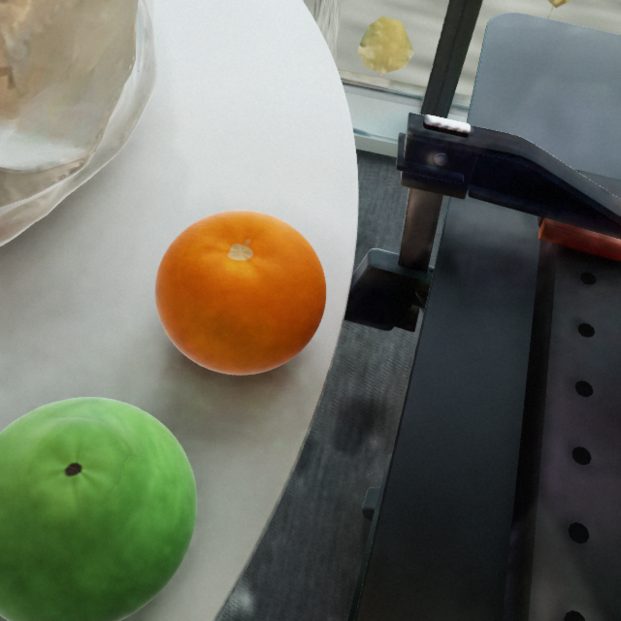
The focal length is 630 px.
Question: What is the distance between the camera and the point at x=264, y=530? (in centimetres)
Answer: 25 centimetres

Question: What's nearer the camera in this picture, the point at x=272, y=152 or the orange fruit at x=218, y=283?
Answer: the orange fruit at x=218, y=283

Question: distance camera the point at x=300, y=493
(in centimetres)
Answer: 105 centimetres

Question: what depth is the point at x=581, y=595 at
(in centimetres)
Answer: 18 centimetres

